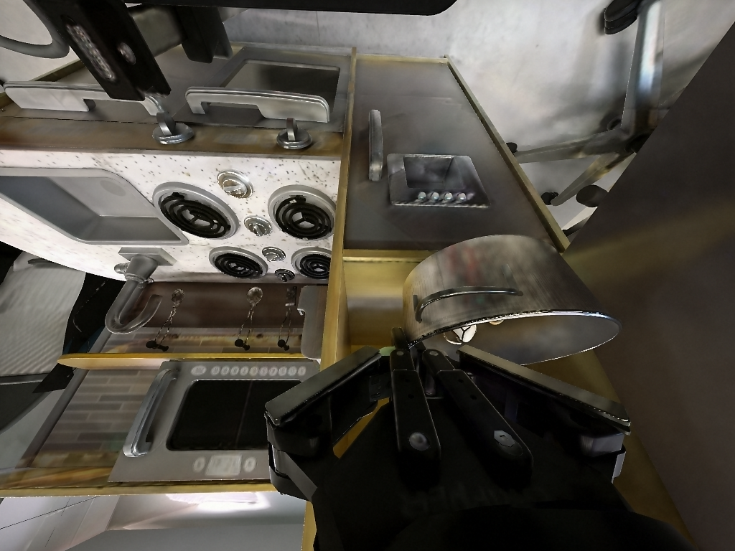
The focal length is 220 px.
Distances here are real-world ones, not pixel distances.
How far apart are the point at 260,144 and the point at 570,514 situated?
1.487 feet

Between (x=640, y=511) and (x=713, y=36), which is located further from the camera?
(x=713, y=36)

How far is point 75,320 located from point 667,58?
1927mm

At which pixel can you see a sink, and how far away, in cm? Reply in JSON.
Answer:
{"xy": [75, 202], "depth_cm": 46.4}

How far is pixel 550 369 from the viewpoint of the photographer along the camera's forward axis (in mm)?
269

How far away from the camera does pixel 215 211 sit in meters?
0.40

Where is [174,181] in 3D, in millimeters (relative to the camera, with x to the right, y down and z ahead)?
(-320, -156, 358)

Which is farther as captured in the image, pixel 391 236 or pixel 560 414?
pixel 391 236

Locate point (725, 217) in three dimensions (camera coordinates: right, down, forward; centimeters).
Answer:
(16.9, -2.8, 10.2)

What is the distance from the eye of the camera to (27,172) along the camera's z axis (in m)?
0.34

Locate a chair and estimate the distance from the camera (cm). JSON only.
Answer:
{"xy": [611, 153], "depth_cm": 73.9}

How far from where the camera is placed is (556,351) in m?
0.17

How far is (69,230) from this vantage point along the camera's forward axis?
46.1 centimetres

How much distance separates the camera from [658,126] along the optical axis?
0.12m

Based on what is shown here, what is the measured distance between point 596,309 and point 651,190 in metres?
0.10

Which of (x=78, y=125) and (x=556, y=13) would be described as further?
(x=556, y=13)

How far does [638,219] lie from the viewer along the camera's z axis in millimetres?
142

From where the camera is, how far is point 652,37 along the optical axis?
53.5cm

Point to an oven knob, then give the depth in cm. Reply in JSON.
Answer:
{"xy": [166, 132], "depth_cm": 32.7}

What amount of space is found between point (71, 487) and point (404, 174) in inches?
25.05
